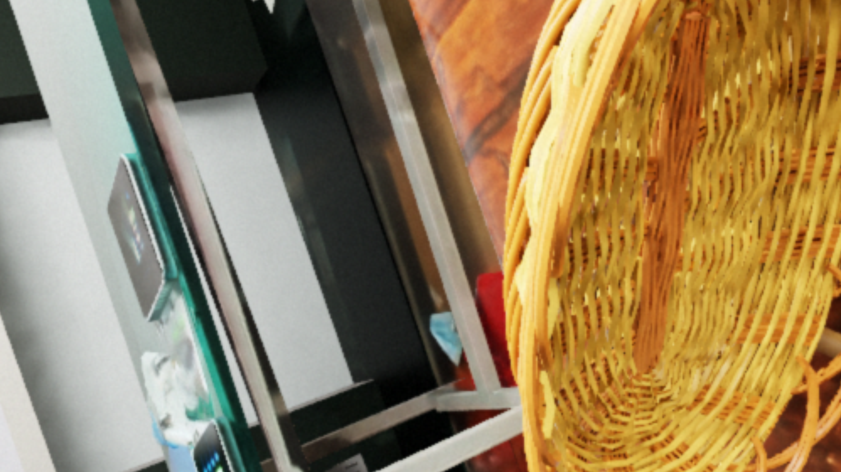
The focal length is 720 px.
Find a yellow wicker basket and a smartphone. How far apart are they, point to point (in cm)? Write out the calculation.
Yellow wicker basket: at (656, 380), depth: about 23.6 cm
Smartphone: at (154, 260), depth: about 97.9 cm
Offset across the image: about 47.4 cm
Depth offset = 97.9 - 23.6 = 74.3 cm
Straight-line distance = sqrt(offset across the image^2 + depth offset^2) = sqrt(47.4^2 + 74.3^2) = 88.1 cm
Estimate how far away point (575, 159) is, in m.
0.127
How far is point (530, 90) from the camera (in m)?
0.167
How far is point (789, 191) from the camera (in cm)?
22.6
